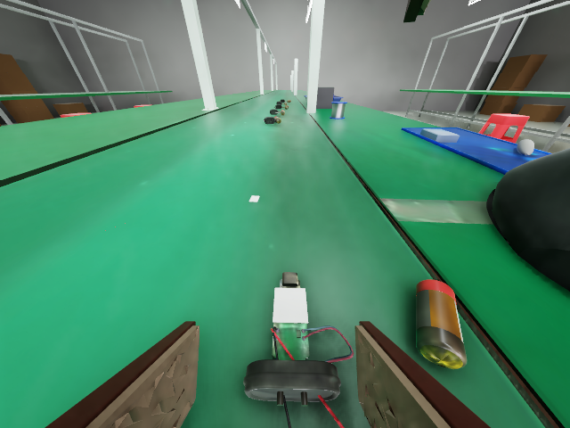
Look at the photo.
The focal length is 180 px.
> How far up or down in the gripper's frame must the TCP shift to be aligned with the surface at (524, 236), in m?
It's 0.040 metres up in the gripper's frame.
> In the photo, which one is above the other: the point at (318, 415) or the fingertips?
In the photo, the fingertips are above the point at (318, 415).
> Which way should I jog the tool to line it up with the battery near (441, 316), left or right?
Right for the battery near (441, 316).
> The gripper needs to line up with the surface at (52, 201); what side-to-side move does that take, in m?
Maybe 0.222 metres to the left.
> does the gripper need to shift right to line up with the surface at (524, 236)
yes
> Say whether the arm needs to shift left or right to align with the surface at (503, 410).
I'd say right.
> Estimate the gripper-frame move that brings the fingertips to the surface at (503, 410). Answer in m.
The gripper should go 0.084 metres to the right, 0.024 metres down and 0.011 metres forward.
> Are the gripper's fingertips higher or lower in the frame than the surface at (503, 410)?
In the frame, the gripper's fingertips appear higher than the surface at (503, 410).
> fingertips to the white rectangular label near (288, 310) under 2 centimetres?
no
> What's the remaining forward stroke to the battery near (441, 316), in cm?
Still 1.9 centimetres.
